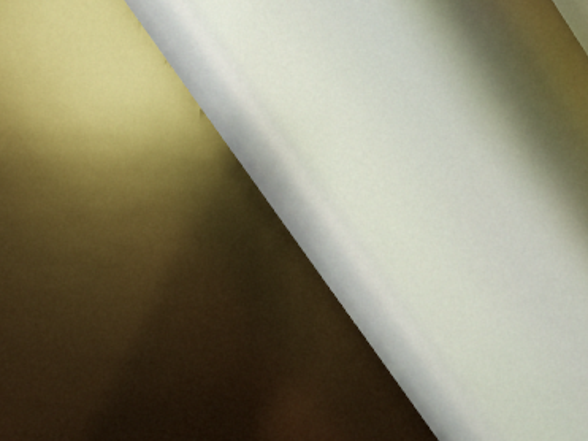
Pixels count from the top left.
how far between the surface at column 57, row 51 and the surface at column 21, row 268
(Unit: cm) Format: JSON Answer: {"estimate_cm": 1.3}
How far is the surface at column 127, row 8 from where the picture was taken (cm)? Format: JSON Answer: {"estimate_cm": 10.8}
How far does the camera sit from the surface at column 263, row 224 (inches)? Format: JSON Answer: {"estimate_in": 4.4}
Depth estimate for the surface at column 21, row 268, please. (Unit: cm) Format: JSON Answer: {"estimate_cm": 11.2}
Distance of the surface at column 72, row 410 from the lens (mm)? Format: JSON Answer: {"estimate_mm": 115}
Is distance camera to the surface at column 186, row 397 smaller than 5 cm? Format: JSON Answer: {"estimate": false}
